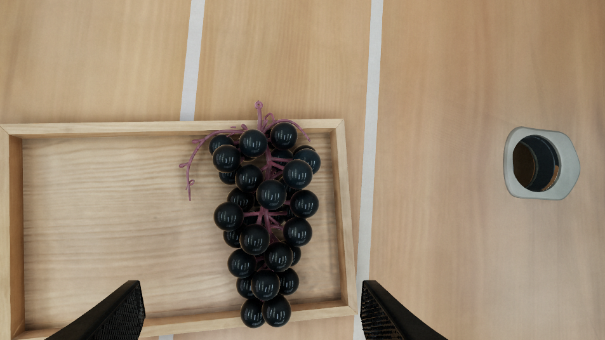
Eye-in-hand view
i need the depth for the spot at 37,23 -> 23.8 cm.
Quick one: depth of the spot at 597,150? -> About 35.6 cm from the camera.
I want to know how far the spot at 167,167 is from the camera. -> Somewhere near 24.2 cm.
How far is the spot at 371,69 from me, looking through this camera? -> 30.5 cm, roughly.
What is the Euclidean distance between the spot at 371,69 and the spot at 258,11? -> Around 11.5 cm, point to point.
